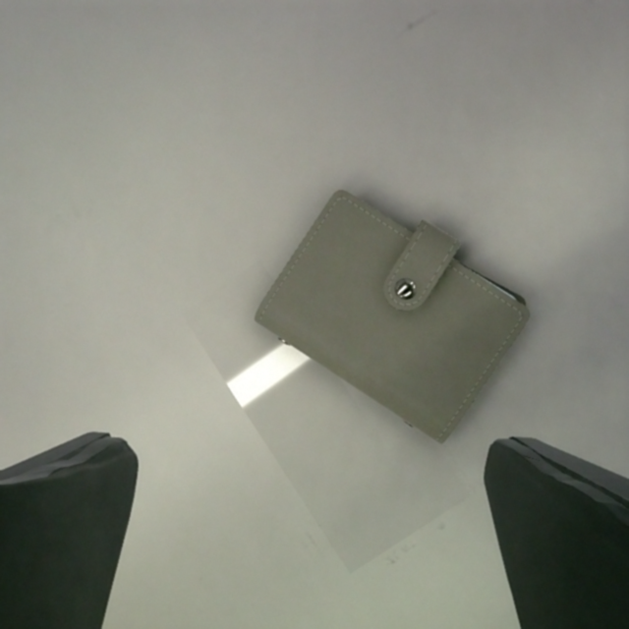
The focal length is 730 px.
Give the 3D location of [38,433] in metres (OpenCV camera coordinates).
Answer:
(-0.143, 0.062, 0.380)

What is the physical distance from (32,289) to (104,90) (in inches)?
4.37

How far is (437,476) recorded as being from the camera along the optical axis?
1.154 ft

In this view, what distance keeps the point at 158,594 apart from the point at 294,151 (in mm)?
233

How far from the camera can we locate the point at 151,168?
0.379m

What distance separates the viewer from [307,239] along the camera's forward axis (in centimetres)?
34.2

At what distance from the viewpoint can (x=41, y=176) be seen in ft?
1.269

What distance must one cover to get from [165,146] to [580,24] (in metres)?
0.213

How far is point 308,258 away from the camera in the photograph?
0.341 m

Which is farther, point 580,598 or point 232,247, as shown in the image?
point 232,247

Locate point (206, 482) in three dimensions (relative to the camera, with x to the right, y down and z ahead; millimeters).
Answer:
(-54, 84, 367)

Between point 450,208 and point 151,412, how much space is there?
0.181 m

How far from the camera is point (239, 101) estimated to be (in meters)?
0.374

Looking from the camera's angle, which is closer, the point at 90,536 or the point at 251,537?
the point at 90,536

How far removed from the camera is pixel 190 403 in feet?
1.214

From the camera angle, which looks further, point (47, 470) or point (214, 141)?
point (214, 141)

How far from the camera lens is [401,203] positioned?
36.0cm

